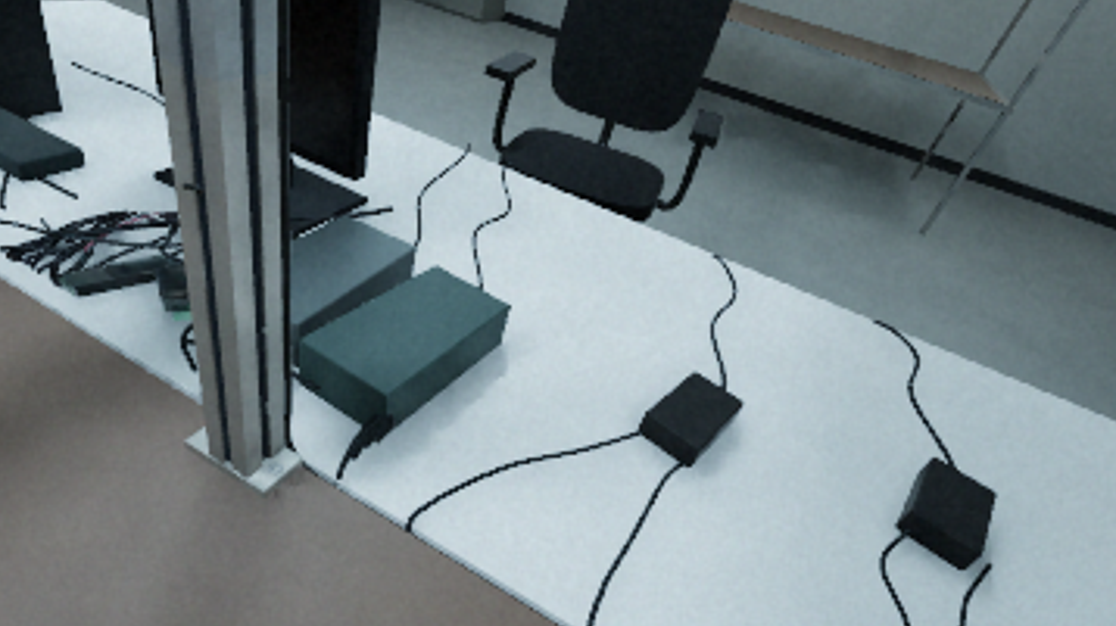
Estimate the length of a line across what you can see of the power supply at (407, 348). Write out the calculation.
Real size ≈ 11.1 cm
Edge pixels: (370, 302), (442, 391)
Size in the image = √((442 − 370)² + (391 − 302)²) = 114 px
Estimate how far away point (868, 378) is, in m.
0.798
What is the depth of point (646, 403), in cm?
66.5
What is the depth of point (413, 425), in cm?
57.0
